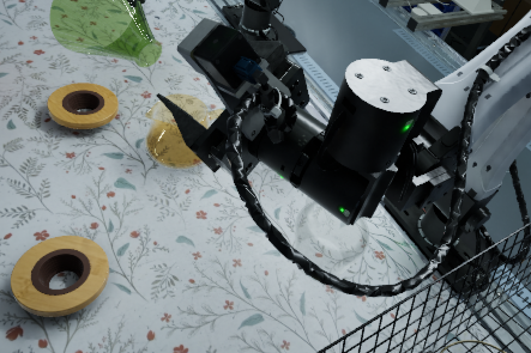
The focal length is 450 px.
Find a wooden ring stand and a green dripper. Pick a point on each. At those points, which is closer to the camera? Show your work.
Wooden ring stand: at (25, 286), depth: about 50.4 cm
Green dripper: at (113, 11), depth: about 42.0 cm
Comparison: 42.0 < 50.4
Answer: green dripper
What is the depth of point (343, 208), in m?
0.345
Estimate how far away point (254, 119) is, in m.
0.352
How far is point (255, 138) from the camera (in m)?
0.367
